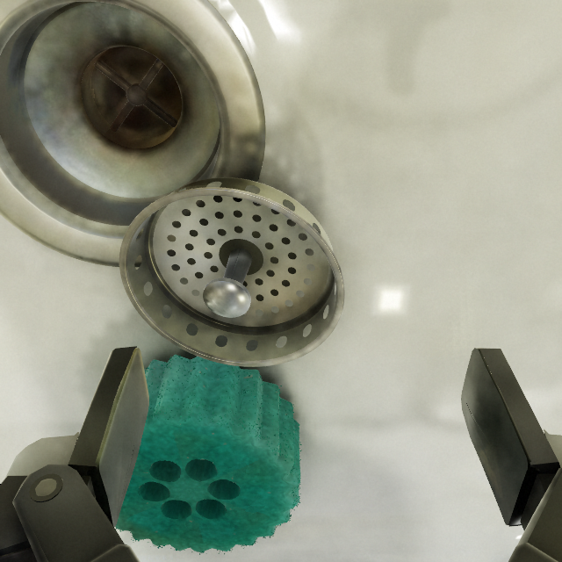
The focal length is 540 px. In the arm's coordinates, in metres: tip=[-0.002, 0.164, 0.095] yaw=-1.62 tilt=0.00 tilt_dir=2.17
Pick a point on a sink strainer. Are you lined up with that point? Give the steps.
Sink strainer: at (233, 241)
Where the gripper would land: (300, 250)
Gap right in the picture ≈ -0.025 m
Gap up in the picture ≈ 0.001 m
Picture right, in the arm's axes = (cos(yaw), sin(yaw)) = (cos(-1.62), sin(-1.62)) = (-0.049, -0.999)
Picture up, in the arm's axes = (-sin(yaw), cos(yaw)) = (0.999, -0.049)
Move = gap right · picture right + gap up · picture up = -0.025 · (-0.049, -0.999) + 0.001 · (0.999, -0.049) = (0.002, 0.025) m
Goal = tip + move = (-0.002, 0.164) + (0.002, 0.025) = (0.000, 0.189) m
Distance to move = √(0.002² + 0.025²) = 0.025 m
Lined up (within 0.02 m)? 0.025 ≥ 0.02, so no
